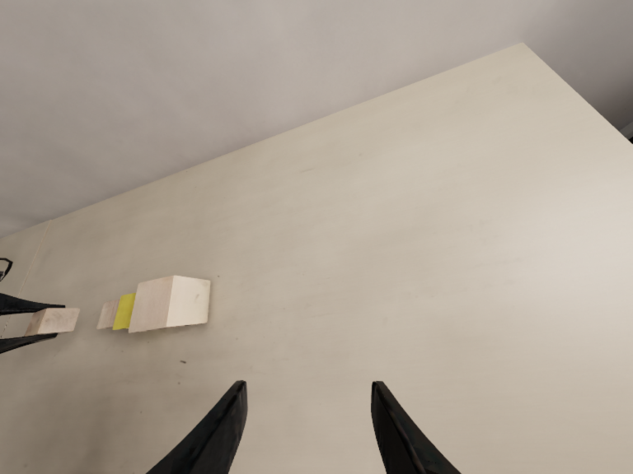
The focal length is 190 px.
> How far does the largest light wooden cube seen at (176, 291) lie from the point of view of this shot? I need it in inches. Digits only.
12.4
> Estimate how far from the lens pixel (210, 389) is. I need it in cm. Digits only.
31.7
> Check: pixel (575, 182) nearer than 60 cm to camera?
yes
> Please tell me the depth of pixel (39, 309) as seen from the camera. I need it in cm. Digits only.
31.3
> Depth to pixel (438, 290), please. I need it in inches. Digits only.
10.8
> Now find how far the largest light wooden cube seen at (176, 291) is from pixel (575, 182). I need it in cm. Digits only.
63.0
